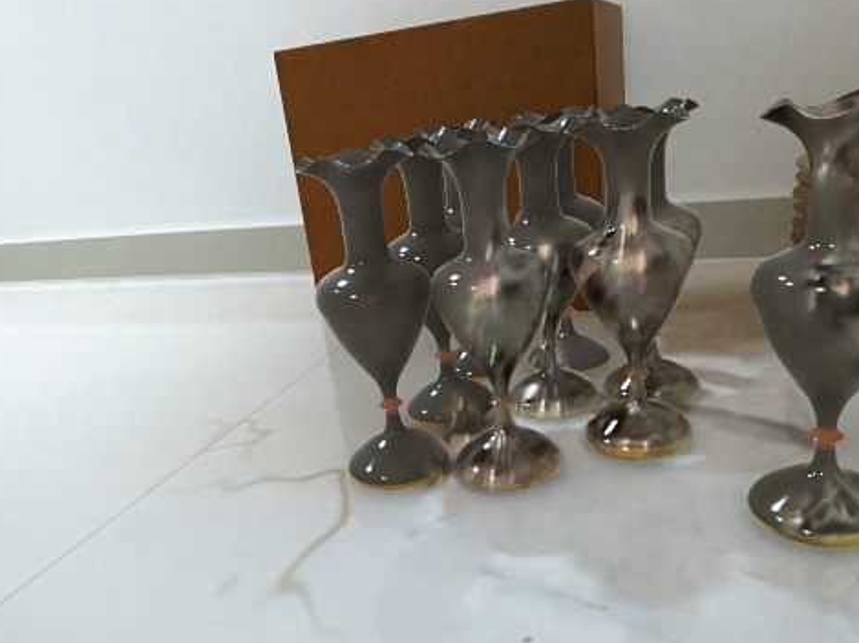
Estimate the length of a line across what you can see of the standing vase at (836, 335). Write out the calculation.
True span ≈ 25.8 cm
Endpoints: (825, 548), (849, 93)
Span in pixels = √((849 − 825)² + (548 − 93)²) = 456 px
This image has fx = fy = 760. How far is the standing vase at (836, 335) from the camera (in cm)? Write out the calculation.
Distance from the camera = focal length × true span ÷ span in pixels = 760 × 25.8 ÷ 456 = 43.0 cm
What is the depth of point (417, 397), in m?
0.694
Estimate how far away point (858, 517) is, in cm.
44.2
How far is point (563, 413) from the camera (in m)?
0.650
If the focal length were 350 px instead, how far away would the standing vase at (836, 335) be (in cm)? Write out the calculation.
Distance from the camera = focal length × true span ÷ span in pixels = 350 × 25.8 ÷ 456 = 19.8 cm
